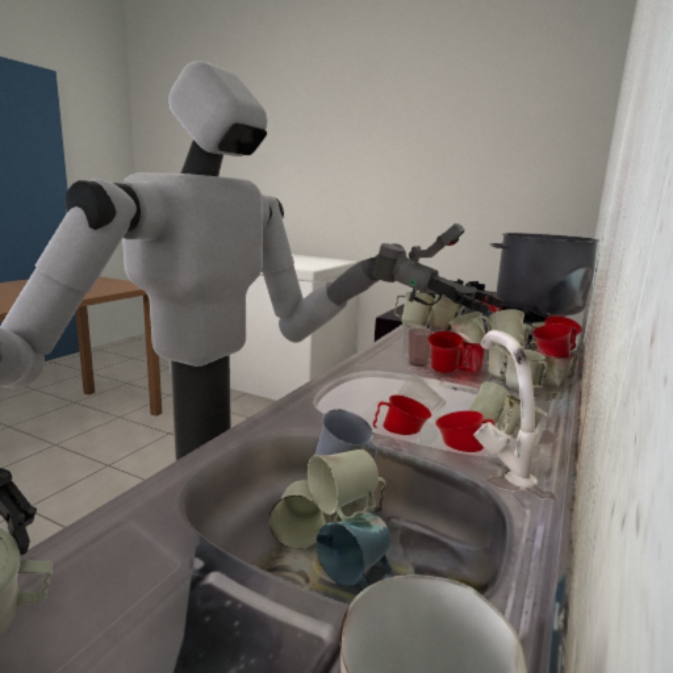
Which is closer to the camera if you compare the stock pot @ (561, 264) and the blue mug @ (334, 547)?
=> the blue mug
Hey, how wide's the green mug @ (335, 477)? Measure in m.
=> 0.109 metres
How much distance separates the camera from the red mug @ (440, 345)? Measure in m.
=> 1.302 metres
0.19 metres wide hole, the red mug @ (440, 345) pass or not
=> yes
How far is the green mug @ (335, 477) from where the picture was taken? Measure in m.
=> 0.699 metres
